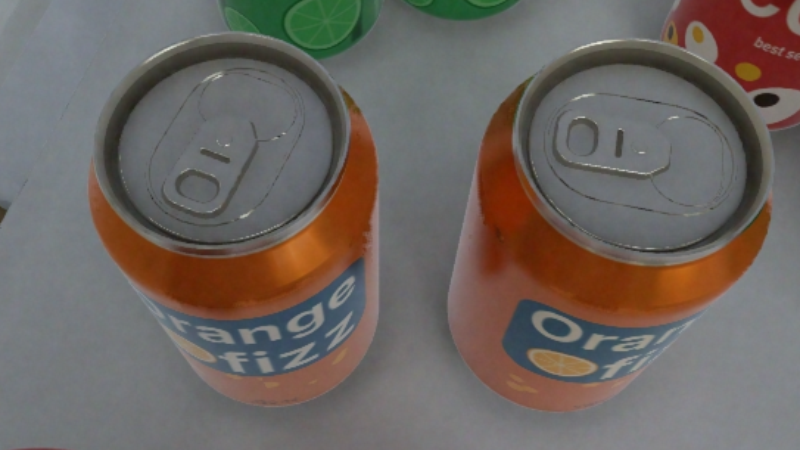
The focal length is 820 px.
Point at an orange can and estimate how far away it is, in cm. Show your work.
Pixel: (598, 230)
Edge pixels: (495, 110), (693, 322)
Apparent size = sqrt((693 - 495)^2 + (322 - 110)^2) = 290 px
Actual size: about 6.3 cm
Depth = focal length * actual size / apparent size = 820 * 6.3 / 290 = 17.8 cm
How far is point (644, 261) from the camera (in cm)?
16.1
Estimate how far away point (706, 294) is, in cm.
17.0
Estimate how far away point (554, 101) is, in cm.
18.0
